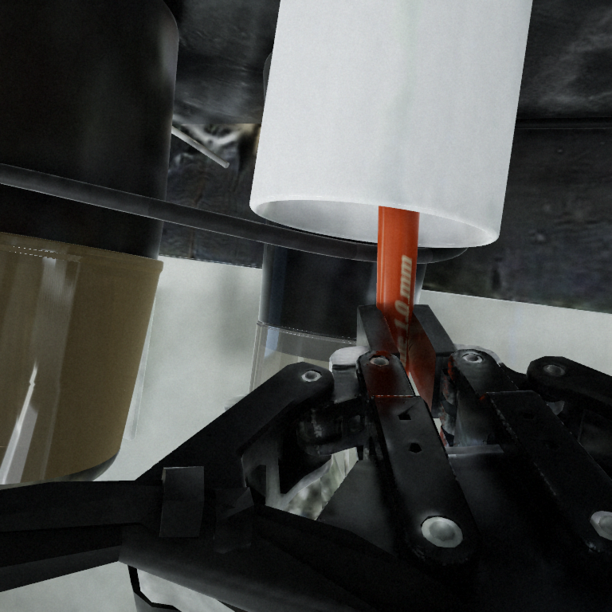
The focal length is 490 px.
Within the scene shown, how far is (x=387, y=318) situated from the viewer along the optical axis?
0.161 m

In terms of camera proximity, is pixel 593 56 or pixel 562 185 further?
pixel 562 185

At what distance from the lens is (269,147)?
0.140 meters

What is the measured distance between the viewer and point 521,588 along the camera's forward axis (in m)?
0.071

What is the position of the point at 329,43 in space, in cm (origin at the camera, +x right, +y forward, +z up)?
(0.6, 12.6, 6.7)

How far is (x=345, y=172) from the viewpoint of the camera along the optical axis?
123mm

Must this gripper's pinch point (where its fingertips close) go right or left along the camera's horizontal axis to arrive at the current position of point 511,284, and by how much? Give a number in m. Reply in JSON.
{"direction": "right", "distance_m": 0.087}

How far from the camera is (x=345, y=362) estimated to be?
13.7 cm

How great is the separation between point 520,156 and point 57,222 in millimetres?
242

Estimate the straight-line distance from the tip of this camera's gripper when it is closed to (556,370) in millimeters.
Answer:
61

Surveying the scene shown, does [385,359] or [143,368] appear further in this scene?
[143,368]

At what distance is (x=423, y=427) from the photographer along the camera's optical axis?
9.5 centimetres

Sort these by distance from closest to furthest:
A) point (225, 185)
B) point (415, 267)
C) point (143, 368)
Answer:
point (415, 267) < point (225, 185) < point (143, 368)

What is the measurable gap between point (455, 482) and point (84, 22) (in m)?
0.190

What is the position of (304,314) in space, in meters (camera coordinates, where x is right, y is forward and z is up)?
(-0.001, 0.225, -0.004)

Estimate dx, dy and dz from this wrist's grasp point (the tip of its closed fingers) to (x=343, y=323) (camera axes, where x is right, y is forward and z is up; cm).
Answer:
(-1.3, 5.0, 0.0)

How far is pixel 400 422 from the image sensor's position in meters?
0.096

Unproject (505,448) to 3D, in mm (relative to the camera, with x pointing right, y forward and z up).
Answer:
(38, 95, -27)

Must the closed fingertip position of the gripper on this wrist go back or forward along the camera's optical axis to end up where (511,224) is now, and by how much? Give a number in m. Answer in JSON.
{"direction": "forward", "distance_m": 0.109}

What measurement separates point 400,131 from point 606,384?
0.252ft

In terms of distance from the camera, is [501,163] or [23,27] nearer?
[501,163]

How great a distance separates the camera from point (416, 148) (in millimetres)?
121

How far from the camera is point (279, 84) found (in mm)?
139

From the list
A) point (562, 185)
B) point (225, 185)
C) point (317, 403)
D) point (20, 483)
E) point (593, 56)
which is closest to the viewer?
point (317, 403)

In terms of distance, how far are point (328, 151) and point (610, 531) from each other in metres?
0.097

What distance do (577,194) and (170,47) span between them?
219 mm

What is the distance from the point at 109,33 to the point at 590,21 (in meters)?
0.178
